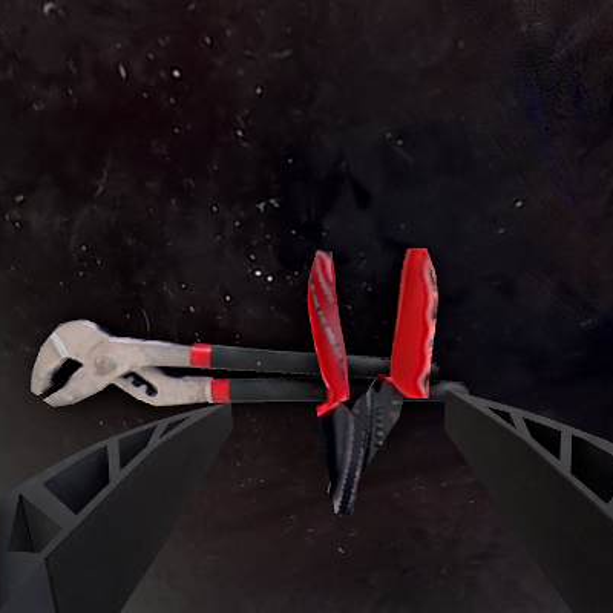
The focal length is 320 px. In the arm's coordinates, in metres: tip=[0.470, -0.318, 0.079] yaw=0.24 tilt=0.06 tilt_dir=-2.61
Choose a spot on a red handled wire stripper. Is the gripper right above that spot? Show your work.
Red handled wire stripper: pixel (345, 457)
Going straight down, the gripper lands at: (339, 363)
Error right in the image ≈ 0.003 m
Error up in the image ≈ -0.048 m
Image right, in the arm's axes = (cos(yaw), sin(yaw)) = (cos(0.24), sin(0.24)) = (0.971, 0.238)
Image up, in the arm's axes = (-sin(yaw), cos(yaw)) = (-0.238, 0.971)
Move = error right · image right + error up · image up = 0.003 · (0.971, 0.238) + (-0.048) · (-0.238, 0.971) = (0.014, -0.046) m
Target = tip + move = (0.470, -0.318) + (0.014, -0.046) = (0.484, -0.364) m
Length of the move = √(0.014² + (-0.046)²) = 0.048 m
Lined up (within 0.02 m)? 0.048 ≥ 0.02, so no
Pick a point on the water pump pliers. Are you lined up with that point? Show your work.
Water pump pliers: pixel (77, 344)
Going straight down, the gripper lands at: (339, 363)
Error right in the image ≈ -0.150 m
Error up in the image ≈ 0.009 m
Image right, in the arm's axes = (cos(yaw), sin(yaw)) = (cos(0.24), sin(0.24)) = (0.971, 0.238)
Image up, in the arm's axes = (-sin(yaw), cos(yaw)) = (-0.238, 0.971)
Move = error right · image right + error up · image up = -0.150 · (0.971, 0.238) + 0.009 · (-0.238, 0.971) = (-0.148, -0.027) m
Target = tip + move = (0.470, -0.318) + (-0.148, -0.027) = (0.322, -0.345) m
Length of the move = √((-0.148)² + (-0.027)²) = 0.150 m
Lined up (within 0.02 m)? 0.150 ≥ 0.02, so no
